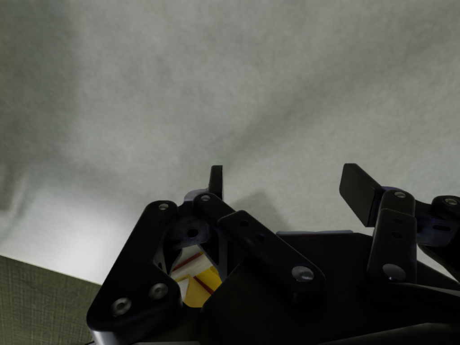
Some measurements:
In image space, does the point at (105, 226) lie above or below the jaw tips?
below
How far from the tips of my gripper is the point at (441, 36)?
189 millimetres
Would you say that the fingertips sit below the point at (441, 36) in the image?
yep
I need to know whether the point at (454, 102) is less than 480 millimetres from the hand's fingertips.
yep
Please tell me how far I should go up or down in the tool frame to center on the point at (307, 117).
12 millimetres up
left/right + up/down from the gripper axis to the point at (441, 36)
144 millimetres right, 83 millimetres up
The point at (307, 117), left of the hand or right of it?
right
